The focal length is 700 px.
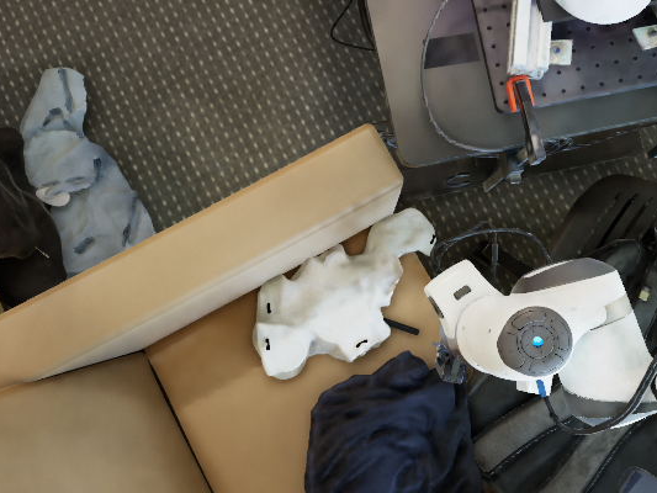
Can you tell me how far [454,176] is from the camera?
1018mm

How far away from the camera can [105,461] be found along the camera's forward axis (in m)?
0.952

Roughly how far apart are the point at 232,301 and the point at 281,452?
26.5cm

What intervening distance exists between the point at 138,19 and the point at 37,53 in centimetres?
25.0

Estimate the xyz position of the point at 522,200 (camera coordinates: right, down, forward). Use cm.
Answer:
(44.1, -10.5, 158.6)

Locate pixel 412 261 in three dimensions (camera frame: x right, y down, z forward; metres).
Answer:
(0.142, 0.026, 1.186)

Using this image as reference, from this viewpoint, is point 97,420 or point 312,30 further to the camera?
point 312,30

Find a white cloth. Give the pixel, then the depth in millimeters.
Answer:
[297,312], 1142 millimeters

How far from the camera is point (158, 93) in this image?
164.6 cm

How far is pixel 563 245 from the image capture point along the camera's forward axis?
3.806ft

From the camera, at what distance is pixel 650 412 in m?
0.688

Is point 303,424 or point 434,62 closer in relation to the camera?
point 434,62

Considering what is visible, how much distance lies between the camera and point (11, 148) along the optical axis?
152.3 centimetres

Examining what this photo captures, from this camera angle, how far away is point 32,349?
939mm

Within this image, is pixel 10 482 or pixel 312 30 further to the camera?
pixel 312 30

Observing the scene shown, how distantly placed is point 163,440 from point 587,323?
2.249ft

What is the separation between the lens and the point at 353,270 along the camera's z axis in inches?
45.16

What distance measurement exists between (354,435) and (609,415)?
453mm
